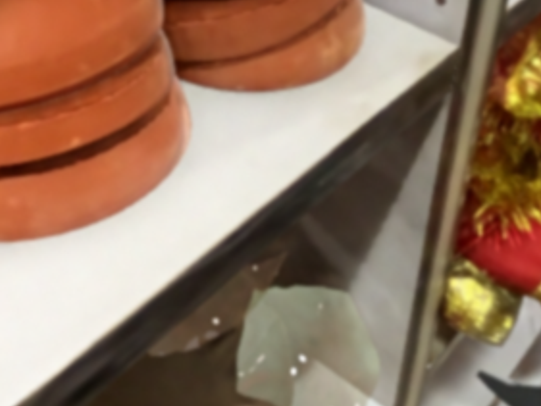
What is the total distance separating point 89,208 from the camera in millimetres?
284

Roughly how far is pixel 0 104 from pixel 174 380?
0.275 meters

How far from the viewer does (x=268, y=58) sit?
330mm

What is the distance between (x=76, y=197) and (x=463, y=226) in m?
0.300

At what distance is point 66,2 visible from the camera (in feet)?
0.822

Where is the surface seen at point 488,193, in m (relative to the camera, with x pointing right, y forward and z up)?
(0.141, 0.515, 0.006)

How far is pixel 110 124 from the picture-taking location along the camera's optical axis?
274 millimetres

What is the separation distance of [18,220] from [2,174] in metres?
0.016

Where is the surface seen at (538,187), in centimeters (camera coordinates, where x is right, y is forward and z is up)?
(17.5, 51.3, 0.9)

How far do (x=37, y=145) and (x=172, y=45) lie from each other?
3.35 inches

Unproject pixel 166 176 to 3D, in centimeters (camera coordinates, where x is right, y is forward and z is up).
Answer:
(-3.7, 30.3, 1.0)

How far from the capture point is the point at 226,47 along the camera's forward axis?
32.4 centimetres

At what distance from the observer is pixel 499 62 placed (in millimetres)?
527

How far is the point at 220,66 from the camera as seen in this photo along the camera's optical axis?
332 mm

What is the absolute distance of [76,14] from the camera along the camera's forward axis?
0.251 m

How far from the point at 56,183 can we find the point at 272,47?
0.337ft

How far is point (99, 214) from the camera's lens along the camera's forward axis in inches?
11.31

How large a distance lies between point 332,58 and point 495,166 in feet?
0.708
